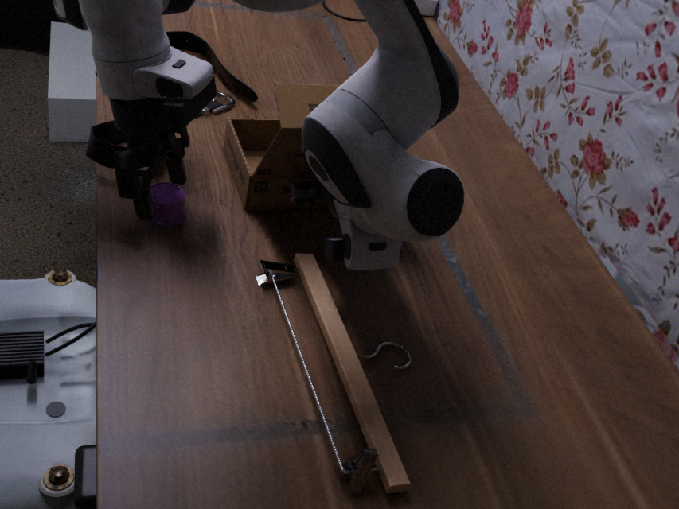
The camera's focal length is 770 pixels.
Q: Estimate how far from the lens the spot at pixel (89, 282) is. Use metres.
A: 2.082m
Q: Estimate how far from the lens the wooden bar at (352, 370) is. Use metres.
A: 0.860m
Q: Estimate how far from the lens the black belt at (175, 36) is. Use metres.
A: 1.361m
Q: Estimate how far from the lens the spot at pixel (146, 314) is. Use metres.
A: 0.886m
